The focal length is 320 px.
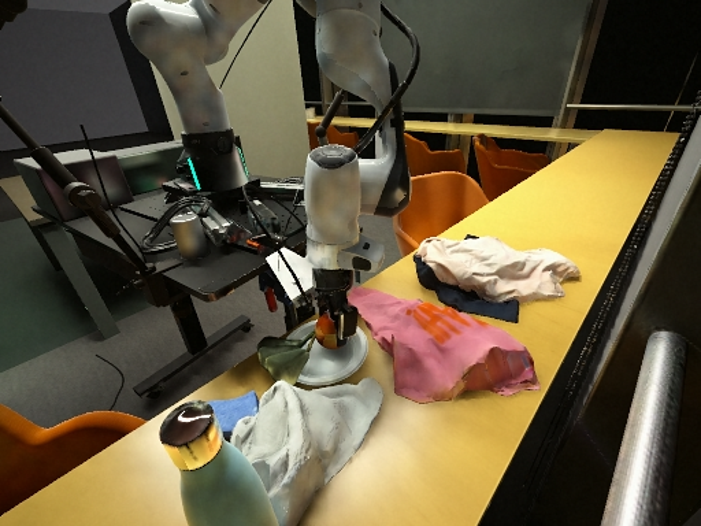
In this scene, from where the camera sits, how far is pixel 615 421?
0.501m

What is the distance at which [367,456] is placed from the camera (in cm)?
46.4

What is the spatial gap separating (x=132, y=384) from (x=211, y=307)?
604mm

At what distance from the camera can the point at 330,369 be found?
1.979ft

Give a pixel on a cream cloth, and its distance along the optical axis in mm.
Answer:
(475, 262), 796 mm

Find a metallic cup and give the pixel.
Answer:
(195, 236)

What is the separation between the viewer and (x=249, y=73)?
75.63 inches

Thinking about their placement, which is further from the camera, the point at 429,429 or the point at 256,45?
the point at 256,45

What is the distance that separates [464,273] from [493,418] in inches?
12.94

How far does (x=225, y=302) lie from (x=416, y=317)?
1.719 metres

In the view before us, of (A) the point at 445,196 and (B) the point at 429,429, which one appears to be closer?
(B) the point at 429,429

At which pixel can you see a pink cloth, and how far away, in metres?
(434, 365), 0.560 metres

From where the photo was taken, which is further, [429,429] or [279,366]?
[279,366]

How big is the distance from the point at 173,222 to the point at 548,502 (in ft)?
3.101

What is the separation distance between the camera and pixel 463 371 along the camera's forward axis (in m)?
0.542

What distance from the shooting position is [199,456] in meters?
0.231

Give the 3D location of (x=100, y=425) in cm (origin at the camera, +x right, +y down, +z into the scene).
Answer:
(-46.0, 29.9, 59.0)

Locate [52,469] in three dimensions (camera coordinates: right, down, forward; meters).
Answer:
(-0.572, 0.396, 0.616)

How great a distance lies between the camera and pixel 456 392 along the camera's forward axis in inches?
21.08

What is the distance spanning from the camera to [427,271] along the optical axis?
794 millimetres

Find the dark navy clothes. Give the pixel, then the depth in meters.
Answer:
(479, 306), 0.731 meters
